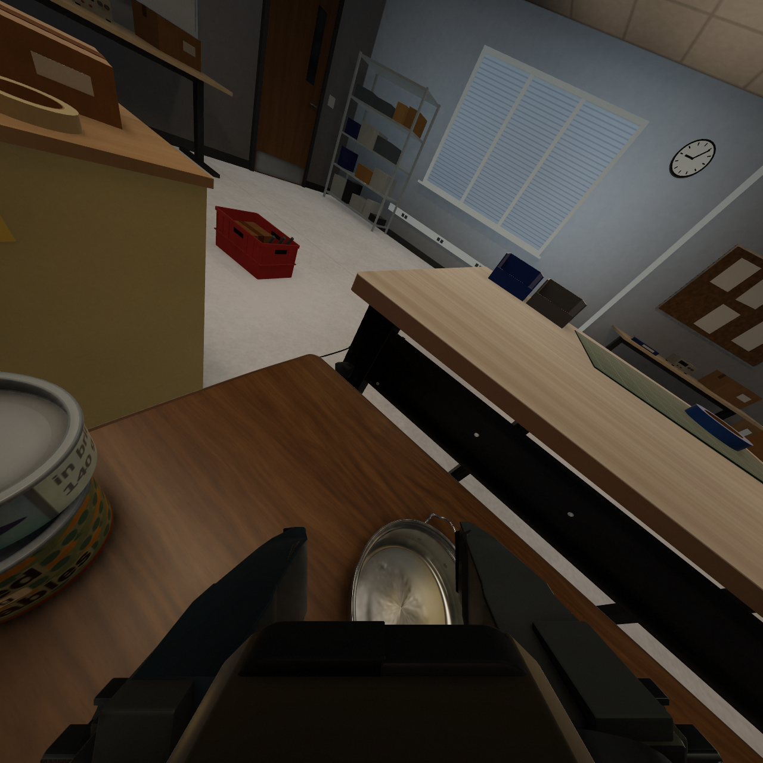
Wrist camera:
How far apart sideways are the gripper tips and the surface at (556, 588), and in what direction? Round it. Spell it out.

right: seventeen centimetres

what correction lines the end effector up with the surface at (14, 608)? horizontal and vertical
Round it. Spell it out.

left: sixteen centimetres; down: four centimetres

From the fingertips, how far forward (along the gripper axis) is the surface at (556, 588)? Round it. Spell it out.

seventeen centimetres

What is the remaining forward travel for the fingers to reach the surface at (384, 520)? Round it. Spell it out.

fourteen centimetres

Does the direction the gripper faces take it within 3 centimetres of the surface at (384, 520)? Answer yes or no.

no

